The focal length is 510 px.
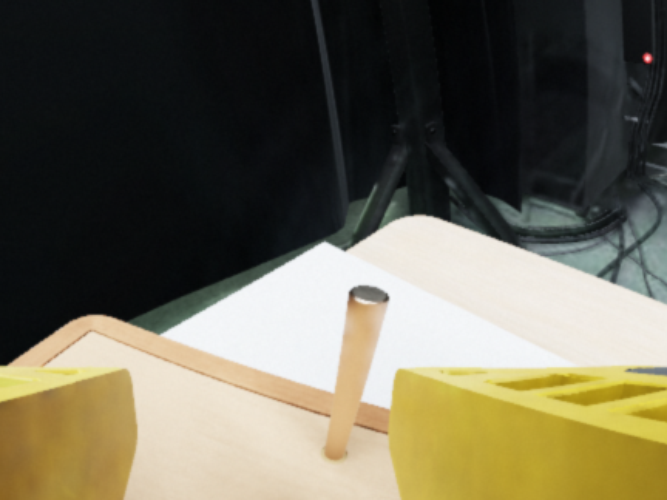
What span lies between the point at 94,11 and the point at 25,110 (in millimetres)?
217

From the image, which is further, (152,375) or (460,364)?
(460,364)

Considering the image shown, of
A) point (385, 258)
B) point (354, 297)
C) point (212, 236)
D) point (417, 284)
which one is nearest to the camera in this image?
point (354, 297)

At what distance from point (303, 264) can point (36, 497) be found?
0.271 meters

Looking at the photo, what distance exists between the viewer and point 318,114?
3.624ft

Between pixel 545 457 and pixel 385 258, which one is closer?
pixel 545 457

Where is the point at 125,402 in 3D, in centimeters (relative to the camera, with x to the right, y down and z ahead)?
(-3.1, 2.3, 7.0)

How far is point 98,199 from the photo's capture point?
92.4cm

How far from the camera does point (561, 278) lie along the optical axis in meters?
0.286

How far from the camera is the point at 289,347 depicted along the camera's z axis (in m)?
0.249

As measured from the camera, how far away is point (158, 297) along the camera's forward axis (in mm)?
1097

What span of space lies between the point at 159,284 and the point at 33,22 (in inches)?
24.18

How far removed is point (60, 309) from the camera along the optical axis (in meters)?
0.966

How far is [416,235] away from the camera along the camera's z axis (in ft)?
1.159

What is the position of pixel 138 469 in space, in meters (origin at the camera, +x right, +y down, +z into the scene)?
(-0.040, 0.047, 0.095)

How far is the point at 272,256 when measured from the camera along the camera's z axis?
1207 millimetres

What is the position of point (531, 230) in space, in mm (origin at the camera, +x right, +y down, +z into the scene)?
(538, -47, 1323)

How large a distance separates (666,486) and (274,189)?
3.710 feet

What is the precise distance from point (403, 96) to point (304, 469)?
3.741 feet

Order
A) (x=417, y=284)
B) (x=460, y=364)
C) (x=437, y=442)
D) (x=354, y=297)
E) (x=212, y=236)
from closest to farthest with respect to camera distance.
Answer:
(x=437, y=442) < (x=354, y=297) < (x=460, y=364) < (x=417, y=284) < (x=212, y=236)

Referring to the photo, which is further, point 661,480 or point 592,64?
point 592,64

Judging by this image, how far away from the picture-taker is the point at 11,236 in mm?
844

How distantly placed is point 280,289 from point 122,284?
85.1cm
